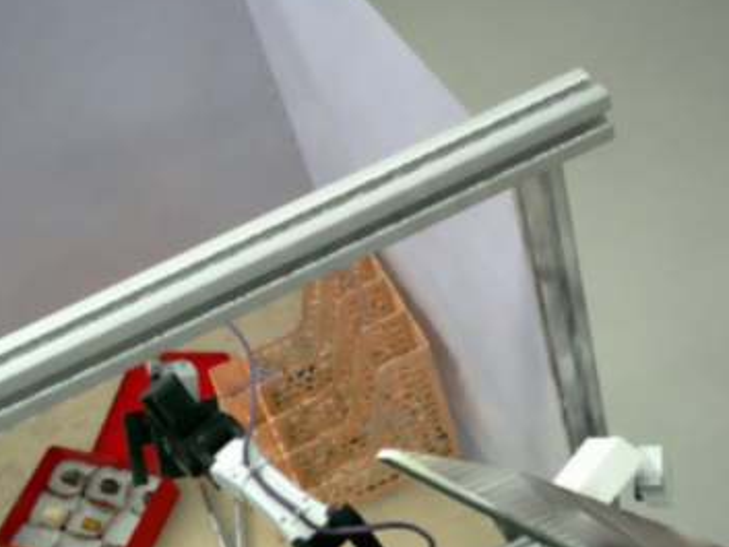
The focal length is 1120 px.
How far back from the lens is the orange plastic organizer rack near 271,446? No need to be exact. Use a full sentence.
The image puts the orange plastic organizer rack near 271,446 at a depth of 6 ft.

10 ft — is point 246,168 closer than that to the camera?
yes

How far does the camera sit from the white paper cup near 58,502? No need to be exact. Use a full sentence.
The white paper cup near 58,502 lies at roughly 6 ft from the camera.

